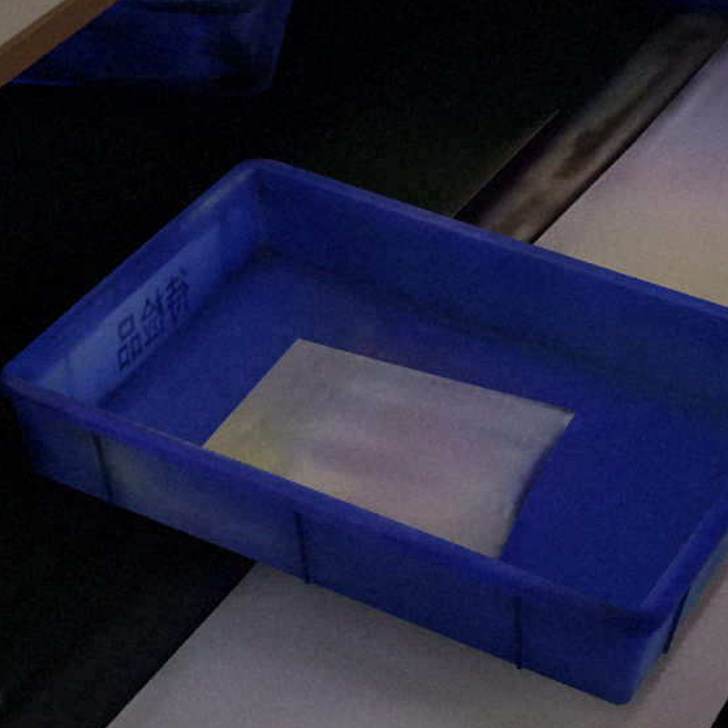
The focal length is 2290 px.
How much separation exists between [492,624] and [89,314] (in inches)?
13.48

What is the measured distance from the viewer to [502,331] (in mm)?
1539

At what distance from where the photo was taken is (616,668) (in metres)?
1.248

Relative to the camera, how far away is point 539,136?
1.747 m

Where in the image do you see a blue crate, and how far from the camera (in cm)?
(642, 558), 136.4 cm

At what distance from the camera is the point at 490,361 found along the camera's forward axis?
1515 mm

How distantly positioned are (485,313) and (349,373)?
0.344 feet

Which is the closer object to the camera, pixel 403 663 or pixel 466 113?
pixel 403 663

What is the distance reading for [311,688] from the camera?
1287 millimetres

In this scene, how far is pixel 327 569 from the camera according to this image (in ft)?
4.373

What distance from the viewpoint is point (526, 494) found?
140.8cm

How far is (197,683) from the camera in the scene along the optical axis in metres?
1.291

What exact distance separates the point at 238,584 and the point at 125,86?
562 millimetres

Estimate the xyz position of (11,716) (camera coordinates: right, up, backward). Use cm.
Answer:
(-19.6, -19.6, -127.5)

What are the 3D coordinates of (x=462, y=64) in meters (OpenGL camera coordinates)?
(0.080, 0.241, -1.845)

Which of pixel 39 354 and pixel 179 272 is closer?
pixel 39 354

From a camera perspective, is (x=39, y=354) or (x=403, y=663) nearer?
(x=403, y=663)

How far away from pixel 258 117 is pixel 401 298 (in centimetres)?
28.1
